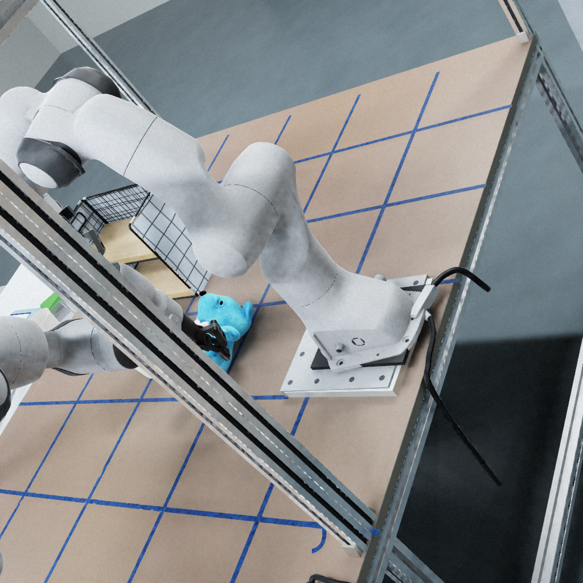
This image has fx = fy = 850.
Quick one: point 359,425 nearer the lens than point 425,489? yes
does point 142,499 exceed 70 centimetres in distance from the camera yes
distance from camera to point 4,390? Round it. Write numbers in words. one hundred eight centimetres
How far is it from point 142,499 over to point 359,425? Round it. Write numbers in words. forty-nine centimetres
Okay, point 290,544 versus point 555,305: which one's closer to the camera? point 290,544
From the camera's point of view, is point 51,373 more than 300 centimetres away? no
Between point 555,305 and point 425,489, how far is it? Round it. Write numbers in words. sixty-four centimetres
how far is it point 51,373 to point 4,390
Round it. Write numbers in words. one hundred seventeen centimetres
